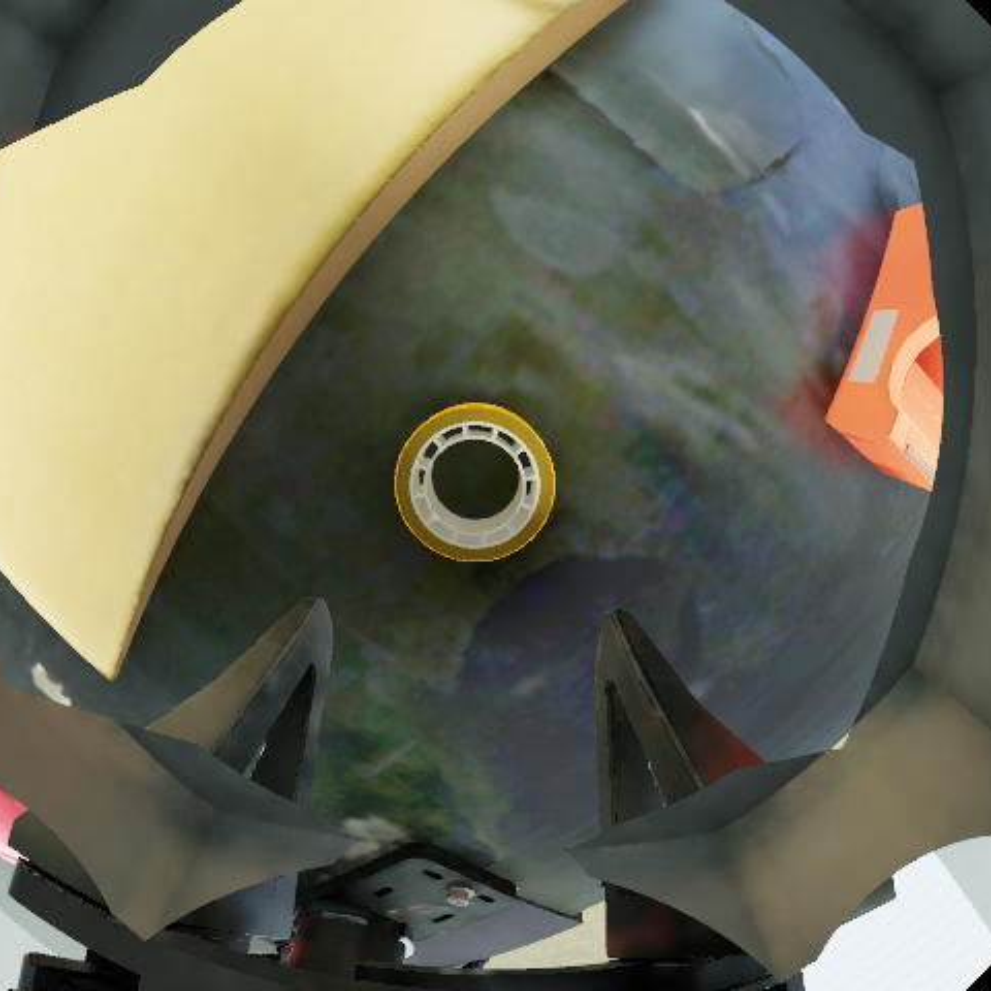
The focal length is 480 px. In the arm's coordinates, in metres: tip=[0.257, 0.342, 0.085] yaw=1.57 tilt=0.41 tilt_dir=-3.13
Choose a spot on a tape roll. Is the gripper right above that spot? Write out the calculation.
Tape roll: at (525, 525)
Going straight down, the gripper lands at: (470, 557)
Offset right in the image ≈ 0.014 m
Offset up in the image ≈ 0.015 m
Image right, in the arm's axes = (cos(yaw), sin(yaw)) = (cos(1.57), sin(1.57)) = (0.001, 1.000)
Image up, in the arm's axes = (-sin(yaw), cos(yaw)) = (-1.000, 0.001)
Move = offset right * image right + offset up * image up = 0.014 * (0.001, 1.000) + 0.015 * (-1.000, 0.001) = (-0.015, 0.014) m
New position = tip + move = (0.257, 0.342) + (-0.015, 0.014) = (0.242, 0.356) m
Length of the move = sqrt((-0.015)^2 + 0.014^2) = 0.021 m
Lined up (within 0.02 m)? 0.021 >= 0.02, so no
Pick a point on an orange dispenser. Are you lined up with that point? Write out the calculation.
Orange dispenser: at (911, 300)
Going straight down, the gripper lands at: (470, 557)
Offset right in the image ≈ 0.135 m
Offset up in the image ≈ 0.096 m
Image right, in the arm's axes = (cos(yaw), sin(yaw)) = (cos(1.57), sin(1.57)) = (0.001, 1.000)
Image up, in the arm's axes = (-sin(yaw), cos(yaw)) = (-1.000, 0.001)
Move = offset right * image right + offset up * image up = 0.135 * (0.001, 1.000) + 0.096 * (-1.000, 0.001) = (-0.096, 0.135) m
New position = tip + move = (0.257, 0.342) + (-0.096, 0.135) = (0.161, 0.477) m
Length of the move = sqrt((-0.096)^2 + 0.135^2) = 0.166 m
Lined up (within 0.02 m)? 0.166 >= 0.02, so no
